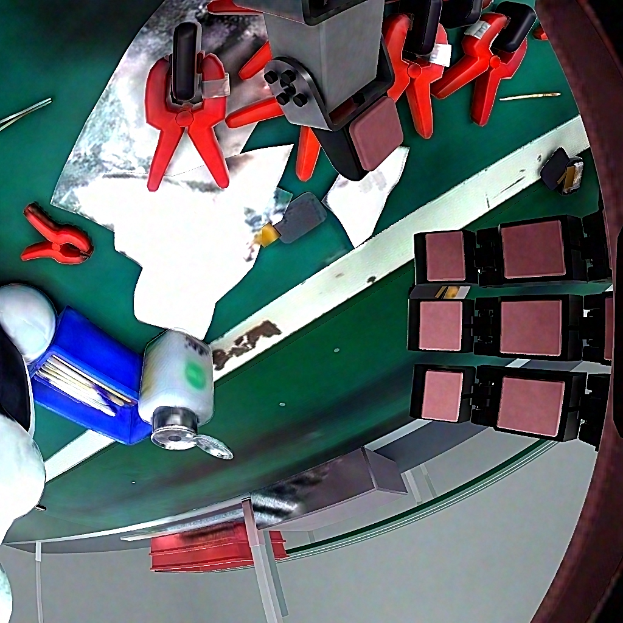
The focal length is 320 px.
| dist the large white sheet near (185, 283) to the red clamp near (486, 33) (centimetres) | 26.9 |
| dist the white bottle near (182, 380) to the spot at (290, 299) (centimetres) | 11.0 |
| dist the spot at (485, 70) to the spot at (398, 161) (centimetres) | 9.2 |
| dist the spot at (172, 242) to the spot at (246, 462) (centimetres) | 41.1 |
